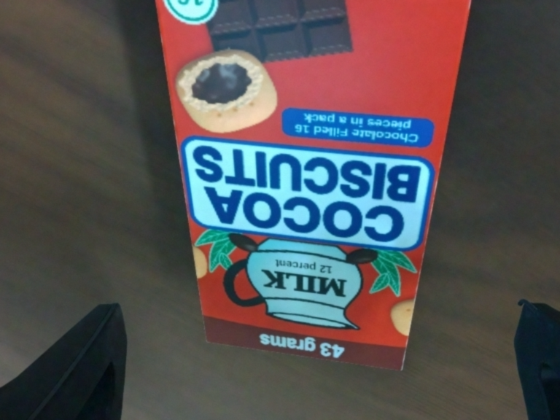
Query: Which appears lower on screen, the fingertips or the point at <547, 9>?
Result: the fingertips
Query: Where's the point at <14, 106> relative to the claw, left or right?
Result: left
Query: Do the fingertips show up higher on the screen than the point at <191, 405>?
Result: yep
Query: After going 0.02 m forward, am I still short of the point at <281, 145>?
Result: yep
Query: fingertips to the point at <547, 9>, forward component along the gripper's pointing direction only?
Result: 5.3 cm
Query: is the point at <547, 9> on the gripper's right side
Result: yep
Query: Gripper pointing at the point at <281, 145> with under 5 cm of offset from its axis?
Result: yep
